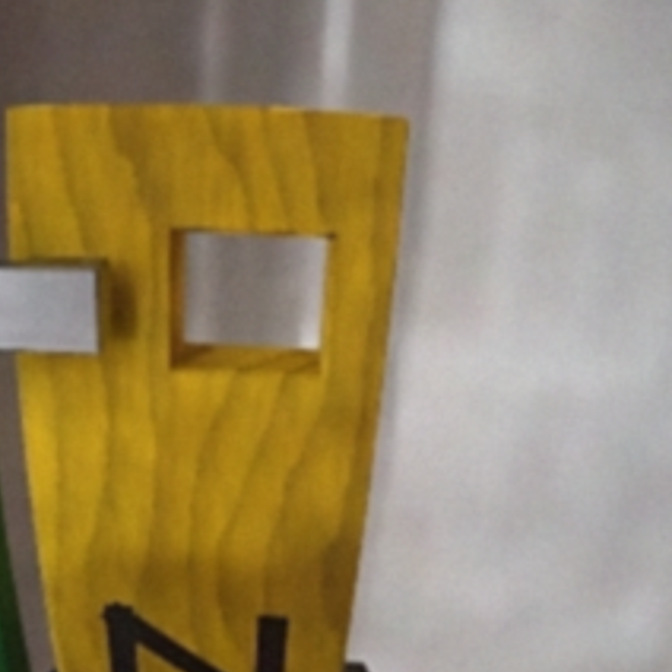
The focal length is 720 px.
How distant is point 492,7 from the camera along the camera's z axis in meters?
0.451

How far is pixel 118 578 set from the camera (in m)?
0.075

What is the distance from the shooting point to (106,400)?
0.223 feet

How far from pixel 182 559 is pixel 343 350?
0.096ft

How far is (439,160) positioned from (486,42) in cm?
8.9

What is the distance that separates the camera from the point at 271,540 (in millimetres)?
74

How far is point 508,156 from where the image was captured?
1.614 ft

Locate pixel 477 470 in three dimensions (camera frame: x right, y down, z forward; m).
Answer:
(0.118, 0.111, 0.589)

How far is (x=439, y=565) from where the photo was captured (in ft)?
2.052

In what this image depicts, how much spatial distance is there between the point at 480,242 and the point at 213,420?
46.6cm

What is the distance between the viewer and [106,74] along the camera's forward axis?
444mm

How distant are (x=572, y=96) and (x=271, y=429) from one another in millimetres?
479

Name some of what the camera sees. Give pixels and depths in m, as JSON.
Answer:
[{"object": "yellow slat", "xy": [194, 603], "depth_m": 0.076}]

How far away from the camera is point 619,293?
0.540 meters

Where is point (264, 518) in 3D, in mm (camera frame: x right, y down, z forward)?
(-7, 19, 73)
